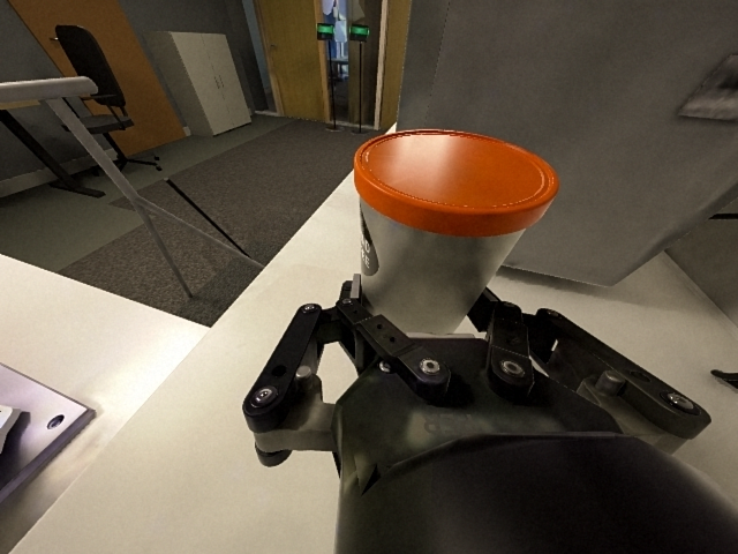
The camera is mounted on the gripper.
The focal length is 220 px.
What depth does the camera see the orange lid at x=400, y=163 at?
The orange lid at x=400, y=163 sits about 8.4 cm away.
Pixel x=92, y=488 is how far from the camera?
15.1 cm or so.
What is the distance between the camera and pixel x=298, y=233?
Around 35.4 cm.
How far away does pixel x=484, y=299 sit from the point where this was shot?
Around 12.4 cm.
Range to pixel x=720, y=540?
Roughly 2.4 cm from the viewpoint.
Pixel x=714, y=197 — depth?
The depth is 18.2 cm.
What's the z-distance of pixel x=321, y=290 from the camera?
27.6 cm from the camera.
